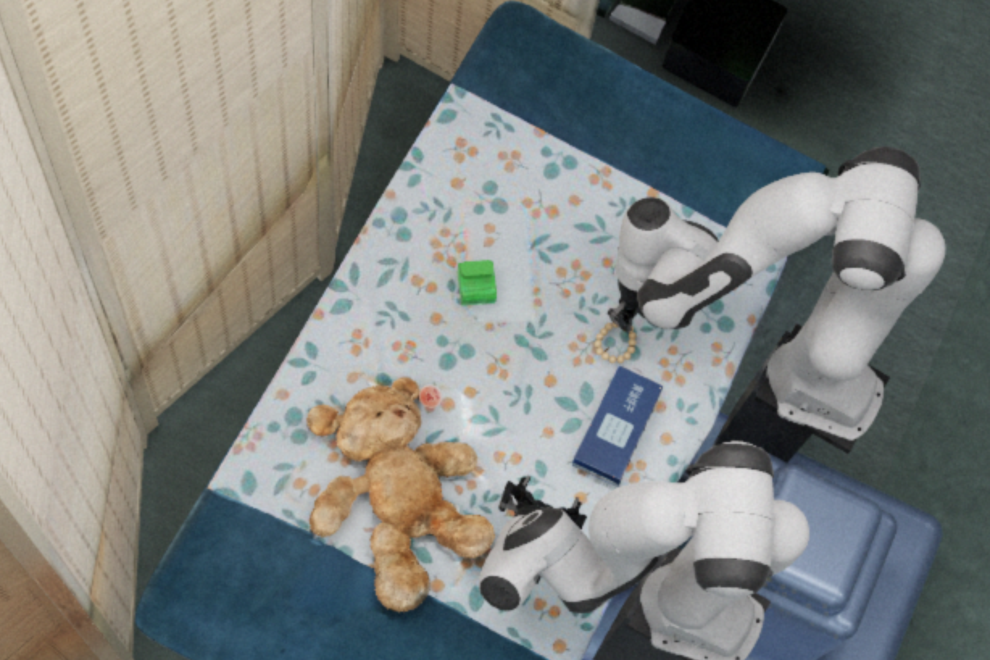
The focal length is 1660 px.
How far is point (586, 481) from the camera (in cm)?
300.0
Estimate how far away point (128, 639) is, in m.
3.424
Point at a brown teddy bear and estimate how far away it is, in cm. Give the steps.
Location: (381, 436)
Edge pixels: (358, 391), (428, 591)
Size in the image = sqrt((428 - 358)^2 + (591 - 391)^2) = 212 px
Actual size ≈ 37.1 cm
Depth = focal length * actual size / size in the image = 1660 * 37.1 / 212 = 290.5 cm
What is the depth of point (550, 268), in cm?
309.2
